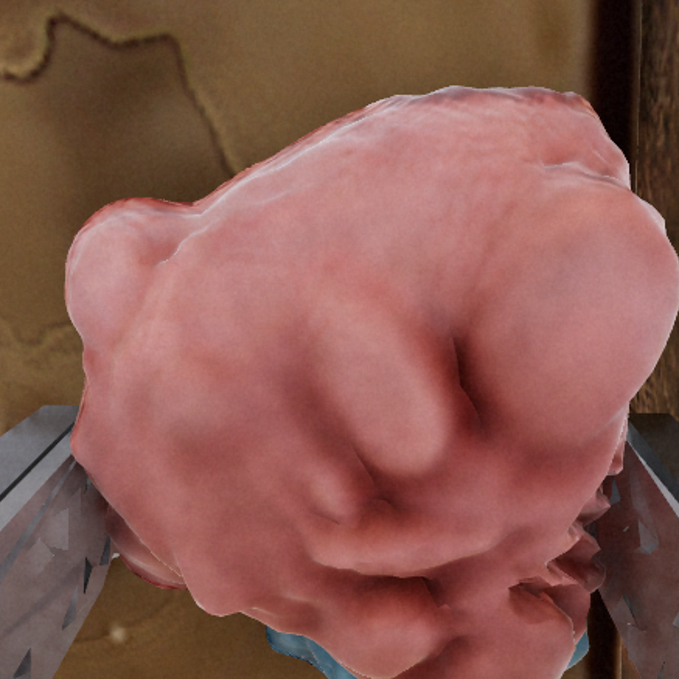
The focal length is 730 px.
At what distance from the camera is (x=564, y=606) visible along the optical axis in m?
0.052

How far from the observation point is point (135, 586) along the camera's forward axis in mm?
125

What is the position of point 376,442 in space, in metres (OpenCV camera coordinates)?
(0.002, 0.006, 0.043)

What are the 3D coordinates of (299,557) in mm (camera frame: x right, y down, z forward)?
(-3, 15, 49)

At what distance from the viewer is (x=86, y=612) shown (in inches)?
2.47

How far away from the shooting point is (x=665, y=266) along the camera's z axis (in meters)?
0.040

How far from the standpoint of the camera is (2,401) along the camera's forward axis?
118mm

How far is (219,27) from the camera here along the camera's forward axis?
0.339ft

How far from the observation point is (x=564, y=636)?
0.157 ft

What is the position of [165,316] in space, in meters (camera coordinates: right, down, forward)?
(-0.011, -0.001, 0.051)

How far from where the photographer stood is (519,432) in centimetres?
4.3

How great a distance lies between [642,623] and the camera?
0.173 feet
